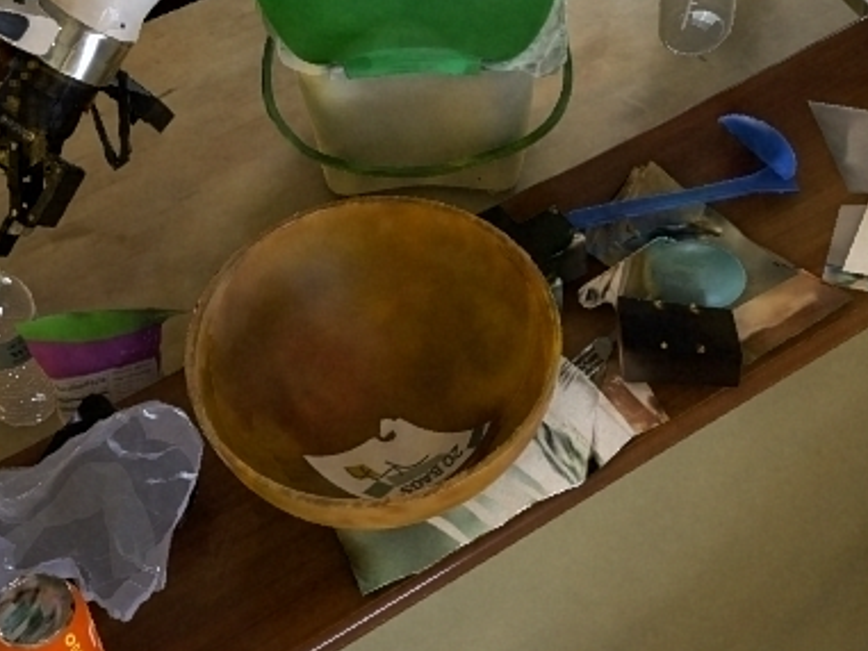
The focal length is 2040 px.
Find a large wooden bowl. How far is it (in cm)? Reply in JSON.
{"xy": [320, 365], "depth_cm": 165.5}
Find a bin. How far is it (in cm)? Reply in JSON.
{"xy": [408, 10], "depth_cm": 174.8}
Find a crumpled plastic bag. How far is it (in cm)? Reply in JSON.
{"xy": [101, 485], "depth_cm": 151.5}
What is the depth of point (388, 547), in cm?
157.2
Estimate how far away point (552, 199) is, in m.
1.819
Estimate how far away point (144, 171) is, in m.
2.013
